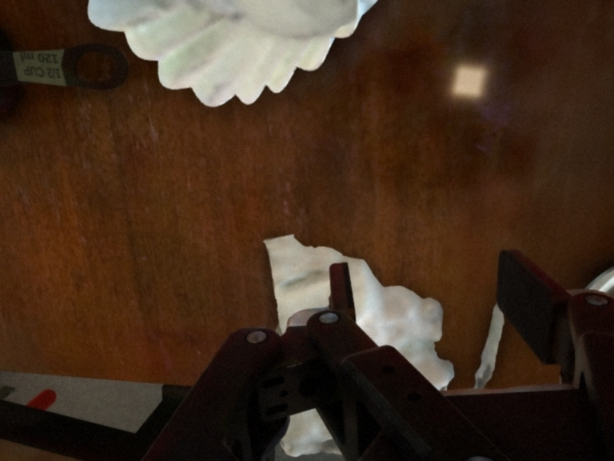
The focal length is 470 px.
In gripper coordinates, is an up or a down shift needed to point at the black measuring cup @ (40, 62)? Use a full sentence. In the tool frame, the vertical direction toward the black measuring cup @ (40, 62) is up.
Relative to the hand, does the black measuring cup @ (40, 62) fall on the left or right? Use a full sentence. To grasp the black measuring cup @ (40, 62), the jaws have to slide left.
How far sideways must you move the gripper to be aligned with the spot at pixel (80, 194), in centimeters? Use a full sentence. For the fingers to line up with the spot at pixel (80, 194), the hand should shift 18.4 centimeters to the left.
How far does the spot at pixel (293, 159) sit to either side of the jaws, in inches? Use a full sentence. Lining my fingers up with the spot at pixel (293, 159) takes a sideways move of 2.0 inches to the left.
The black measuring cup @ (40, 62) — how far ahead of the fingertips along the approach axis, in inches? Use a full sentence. Along the tool axis, the black measuring cup @ (40, 62) sits beyond the tool tip by 3.4 inches.
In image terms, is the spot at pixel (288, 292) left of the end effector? yes
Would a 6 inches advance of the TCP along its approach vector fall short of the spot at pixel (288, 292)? no
